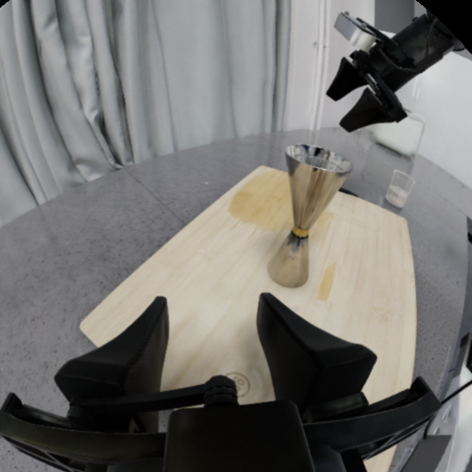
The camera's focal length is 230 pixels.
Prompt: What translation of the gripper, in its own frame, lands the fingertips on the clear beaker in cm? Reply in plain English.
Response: Looks like 36.0 centimetres to the right, 8.1 centimetres up and 21.2 centimetres forward.

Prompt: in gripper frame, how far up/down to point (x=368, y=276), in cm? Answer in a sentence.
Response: The gripper's vertical error to point (x=368, y=276), expressed in its own frame, is 2.0 centimetres down.

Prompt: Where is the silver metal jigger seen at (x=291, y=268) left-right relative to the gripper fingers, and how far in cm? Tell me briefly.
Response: About 6.9 centimetres to the right.

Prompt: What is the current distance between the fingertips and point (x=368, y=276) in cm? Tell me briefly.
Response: Roughly 18.0 centimetres.

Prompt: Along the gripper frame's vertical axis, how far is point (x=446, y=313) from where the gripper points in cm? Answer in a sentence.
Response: You need 5.5 centimetres down.

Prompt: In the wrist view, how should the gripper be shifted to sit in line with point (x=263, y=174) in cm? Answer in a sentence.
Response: That's 9.6 centimetres to the right and 6.4 centimetres up.

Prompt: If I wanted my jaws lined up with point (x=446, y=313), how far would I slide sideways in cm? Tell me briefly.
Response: About 29.5 centimetres to the right, I think.

